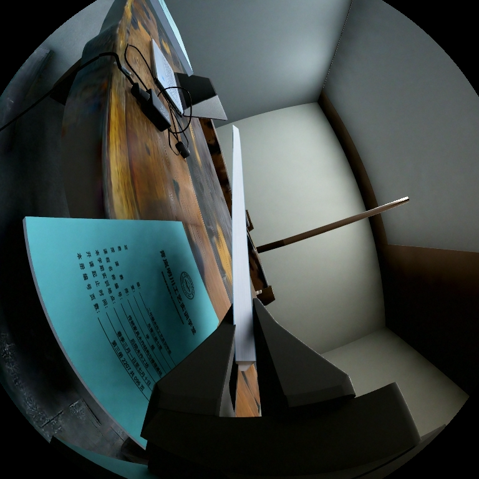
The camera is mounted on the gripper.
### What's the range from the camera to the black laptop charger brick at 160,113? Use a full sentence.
Looking through the camera, the black laptop charger brick at 160,113 is about 31.0 cm away.

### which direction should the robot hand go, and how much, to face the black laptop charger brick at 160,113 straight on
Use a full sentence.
In its own frame, the gripper should go toward the black laptop charger brick at 160,113 by 16.5 cm left and 19.4 cm up.

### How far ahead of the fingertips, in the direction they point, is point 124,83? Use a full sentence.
The axial distance from the jaws to point 124,83 is 22.1 cm.

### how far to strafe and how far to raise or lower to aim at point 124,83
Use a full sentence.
Lining up the fingers on point 124,83 means moving them 20.7 cm left and 24.8 cm up.

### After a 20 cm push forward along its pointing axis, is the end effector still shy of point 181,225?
yes

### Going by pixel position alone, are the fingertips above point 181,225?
No.

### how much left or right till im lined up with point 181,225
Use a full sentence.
The lateral move that lines the hand up with point 181,225 is 11.2 cm left.

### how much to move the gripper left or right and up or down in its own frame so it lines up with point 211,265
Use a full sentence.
The sideways and vertical offset from the gripper's axis to point 211,265 is 7.3 cm left and 16.4 cm down.

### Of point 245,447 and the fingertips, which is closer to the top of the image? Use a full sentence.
The fingertips are nearer the top of the image than point 245,447.

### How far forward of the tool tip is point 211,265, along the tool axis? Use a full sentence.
In the pointing direction, the distance still to close between the jaws and point 211,265 is 32.2 cm.

